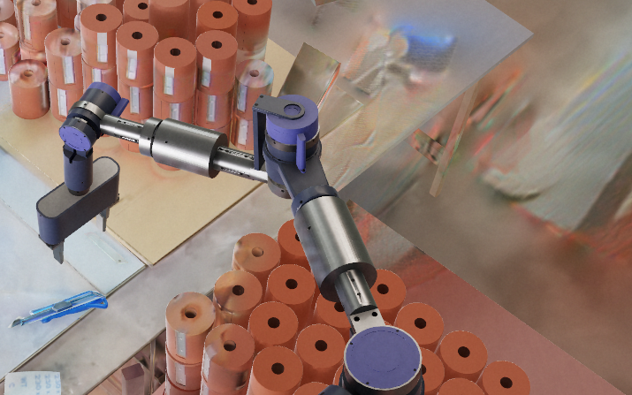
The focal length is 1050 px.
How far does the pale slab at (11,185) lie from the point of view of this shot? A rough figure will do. 7 feet
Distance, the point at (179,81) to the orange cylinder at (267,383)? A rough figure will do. 2 feet
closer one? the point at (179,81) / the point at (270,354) the point at (270,354)
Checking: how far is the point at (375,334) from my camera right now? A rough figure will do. 4 feet
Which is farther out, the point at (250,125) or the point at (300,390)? the point at (250,125)
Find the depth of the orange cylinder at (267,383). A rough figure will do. 5 feet
